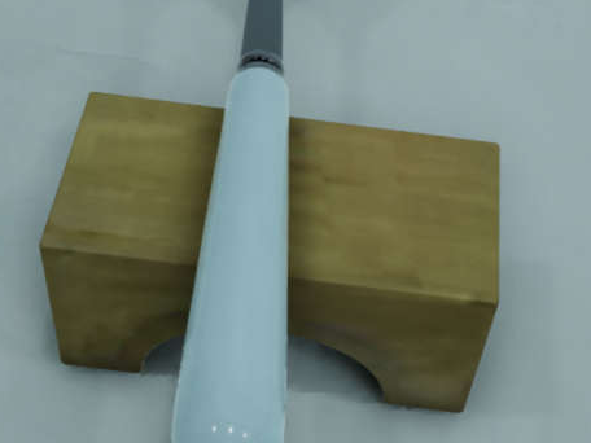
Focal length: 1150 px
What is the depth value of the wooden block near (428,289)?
14.7 cm.
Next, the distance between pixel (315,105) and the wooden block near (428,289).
7.0 cm.
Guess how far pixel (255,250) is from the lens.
13.5 cm.
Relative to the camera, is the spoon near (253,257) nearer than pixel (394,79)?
Yes.
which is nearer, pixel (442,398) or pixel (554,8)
Pixel (442,398).
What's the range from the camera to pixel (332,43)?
21.9 cm.
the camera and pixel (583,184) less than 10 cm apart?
No.
